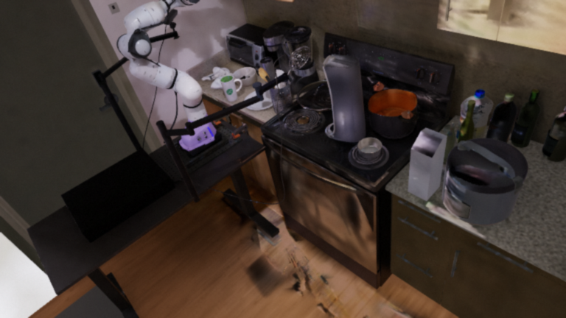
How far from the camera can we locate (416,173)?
1585 millimetres

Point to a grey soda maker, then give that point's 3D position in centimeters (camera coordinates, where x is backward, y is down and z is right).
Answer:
(343,100), at (-177.0, -26.6, 27.3)

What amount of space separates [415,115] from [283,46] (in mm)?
965

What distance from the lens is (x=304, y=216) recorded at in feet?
7.697

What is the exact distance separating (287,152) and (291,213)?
569mm

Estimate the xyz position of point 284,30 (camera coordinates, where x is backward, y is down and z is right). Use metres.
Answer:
(-2.353, -0.777, 0.007)

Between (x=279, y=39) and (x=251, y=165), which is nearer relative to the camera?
(x=279, y=39)

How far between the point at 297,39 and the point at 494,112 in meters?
1.073

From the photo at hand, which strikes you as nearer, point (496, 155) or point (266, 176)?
point (496, 155)

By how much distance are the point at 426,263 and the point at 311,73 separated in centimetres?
123.3

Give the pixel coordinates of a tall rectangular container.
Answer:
(421, 177)

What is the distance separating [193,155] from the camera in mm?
2176

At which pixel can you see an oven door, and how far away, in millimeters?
(343,207), 1942 millimeters

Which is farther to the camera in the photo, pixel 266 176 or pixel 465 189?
pixel 266 176

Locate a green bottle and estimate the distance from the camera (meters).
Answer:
(465, 133), 1.637 meters

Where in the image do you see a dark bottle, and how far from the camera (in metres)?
(500, 121), 1.704 metres

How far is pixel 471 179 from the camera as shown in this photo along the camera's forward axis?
53.91 inches

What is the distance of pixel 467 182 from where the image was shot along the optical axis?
1373mm

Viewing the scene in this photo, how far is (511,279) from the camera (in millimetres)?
1565

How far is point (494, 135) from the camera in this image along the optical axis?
5.770 feet

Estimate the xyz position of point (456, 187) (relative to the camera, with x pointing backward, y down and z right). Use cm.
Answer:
(-142.3, 10.4, 63.5)

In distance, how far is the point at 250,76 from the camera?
262.4 cm

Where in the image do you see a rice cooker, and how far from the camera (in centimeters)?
(488, 179), 134.8 centimeters
